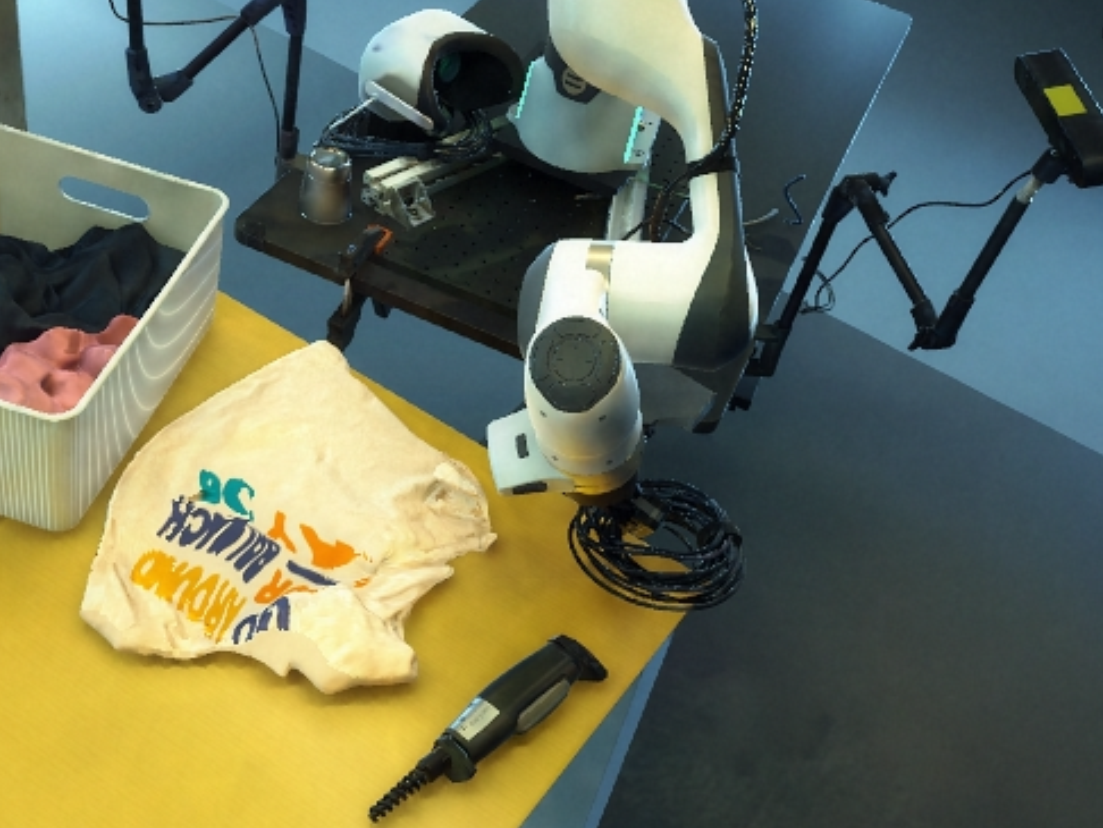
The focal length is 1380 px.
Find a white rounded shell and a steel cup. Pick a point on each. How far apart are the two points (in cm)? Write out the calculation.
White rounded shell: at (416, 91), depth ~ 160.2 cm
Steel cup: at (318, 196), depth ~ 158.4 cm
Gap across the image ~ 16.7 cm
Depth gap = 160.2 - 158.4 = 1.8 cm
Distance = sqrt(gap across the image**2 + depth gap**2) = sqrt(16.7**2 + 1.8**2) = 16.8 cm
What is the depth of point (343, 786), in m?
1.161
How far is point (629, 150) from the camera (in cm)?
168.0
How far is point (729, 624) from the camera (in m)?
2.438
